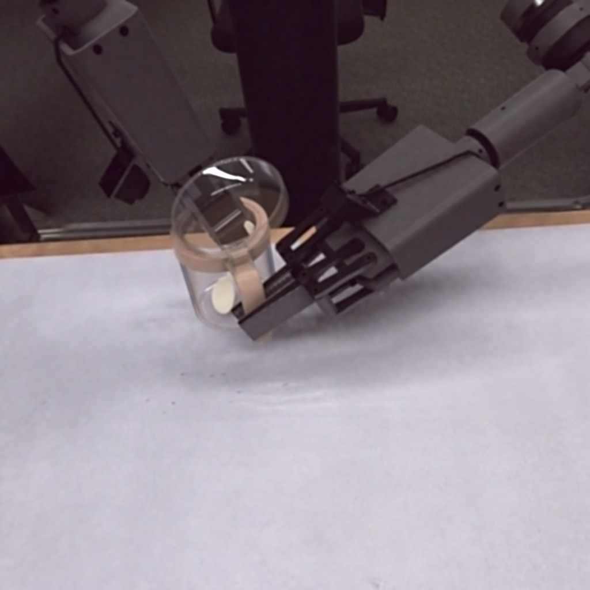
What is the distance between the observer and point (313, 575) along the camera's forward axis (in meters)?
0.334

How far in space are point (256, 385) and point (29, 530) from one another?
0.189m

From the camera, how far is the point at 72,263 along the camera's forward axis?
561 millimetres

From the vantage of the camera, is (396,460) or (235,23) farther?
(235,23)

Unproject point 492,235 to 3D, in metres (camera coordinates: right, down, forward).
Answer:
(0.198, -0.060, 0.536)

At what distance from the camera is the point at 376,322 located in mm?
471

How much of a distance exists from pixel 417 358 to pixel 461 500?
11.9cm

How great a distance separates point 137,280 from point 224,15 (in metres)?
1.334

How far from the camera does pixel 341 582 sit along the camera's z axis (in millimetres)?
330

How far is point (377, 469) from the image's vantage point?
0.378 metres

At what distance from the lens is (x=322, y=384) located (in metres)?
0.431

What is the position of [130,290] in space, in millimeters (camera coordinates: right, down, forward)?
(-161, -4, 525)

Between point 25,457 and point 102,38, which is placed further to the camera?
point 25,457

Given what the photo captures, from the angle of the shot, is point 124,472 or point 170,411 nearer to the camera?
point 124,472

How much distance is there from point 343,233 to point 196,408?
18.1 cm

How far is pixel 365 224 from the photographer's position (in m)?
0.397

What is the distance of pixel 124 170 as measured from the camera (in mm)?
356
